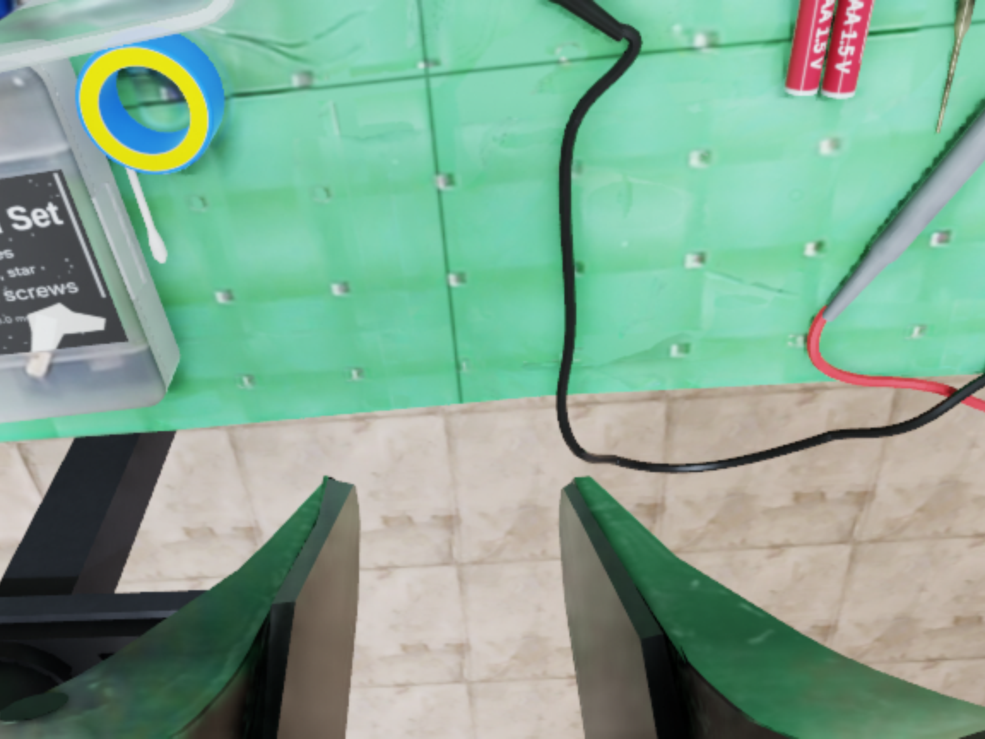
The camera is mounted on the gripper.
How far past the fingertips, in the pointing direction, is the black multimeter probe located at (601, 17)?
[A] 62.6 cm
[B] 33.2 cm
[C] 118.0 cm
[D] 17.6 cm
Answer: D
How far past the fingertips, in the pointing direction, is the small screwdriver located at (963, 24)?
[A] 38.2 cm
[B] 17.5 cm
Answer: B
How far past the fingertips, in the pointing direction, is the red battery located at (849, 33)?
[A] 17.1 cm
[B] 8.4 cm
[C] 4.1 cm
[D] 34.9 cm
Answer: A
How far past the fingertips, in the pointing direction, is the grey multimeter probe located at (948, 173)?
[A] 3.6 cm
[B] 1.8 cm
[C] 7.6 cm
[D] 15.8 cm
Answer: D
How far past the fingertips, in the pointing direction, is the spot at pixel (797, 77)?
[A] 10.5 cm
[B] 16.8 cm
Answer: B
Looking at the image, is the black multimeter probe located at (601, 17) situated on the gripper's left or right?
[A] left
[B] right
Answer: B
